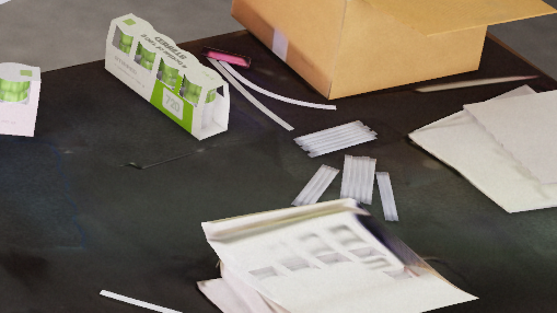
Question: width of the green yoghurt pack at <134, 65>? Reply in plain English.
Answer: The true width of the green yoghurt pack at <134, 65> is 0.1 metres.

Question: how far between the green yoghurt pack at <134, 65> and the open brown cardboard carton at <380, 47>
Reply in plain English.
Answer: The direct distance between the green yoghurt pack at <134, 65> and the open brown cardboard carton at <380, 47> works out to 0.4 metres.

